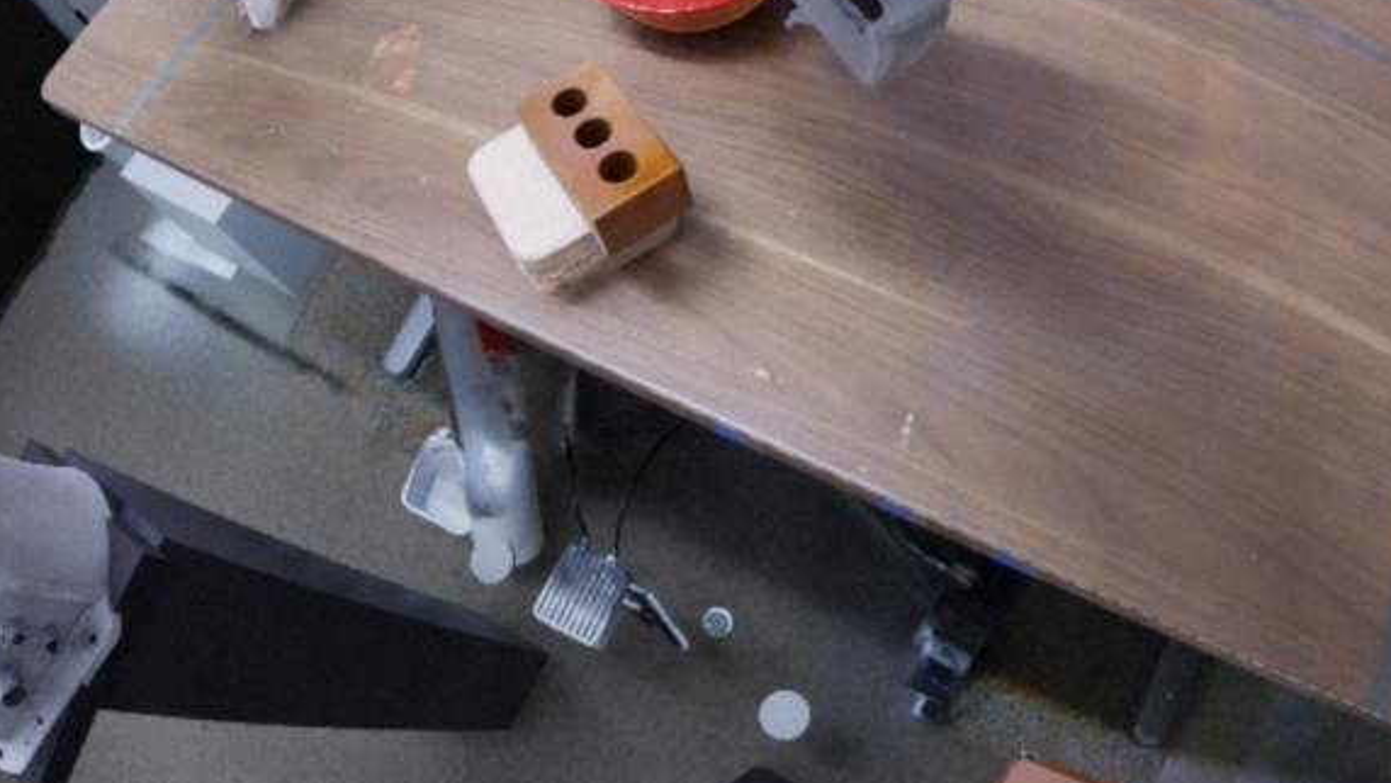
Q: Estimate how far from the lens the brown toy brick @ x=628, y=154 is. Give it in mm. Number only.
A: 448
Q: Does the brown toy brick @ x=628, y=154 measure wider than 100 mm across?
A: No.
